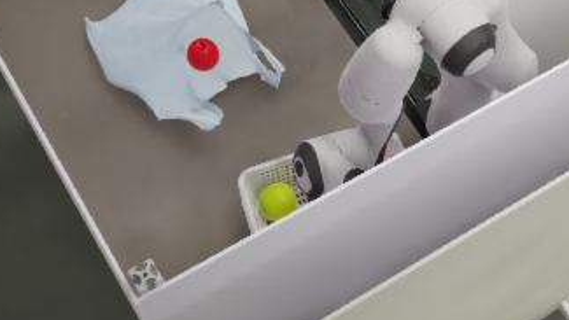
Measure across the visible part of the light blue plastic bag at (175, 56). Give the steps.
True span ≈ 30.9 cm
Edge pixels: (123, 89), (243, 15)
Apparent span = √((243 - 123)² + (89 - 15)²) = 141 px
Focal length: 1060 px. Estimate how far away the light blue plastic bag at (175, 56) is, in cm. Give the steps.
Depth = focal length · true span / apparent span = 1060 · 30.9 / 141 = 232.3 cm
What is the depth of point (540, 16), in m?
2.54
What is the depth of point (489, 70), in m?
2.01
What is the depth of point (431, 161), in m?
1.43
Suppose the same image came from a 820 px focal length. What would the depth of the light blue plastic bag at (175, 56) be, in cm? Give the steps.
Depth = focal length · true span / apparent span = 820 · 30.9 / 141 = 179.7 cm
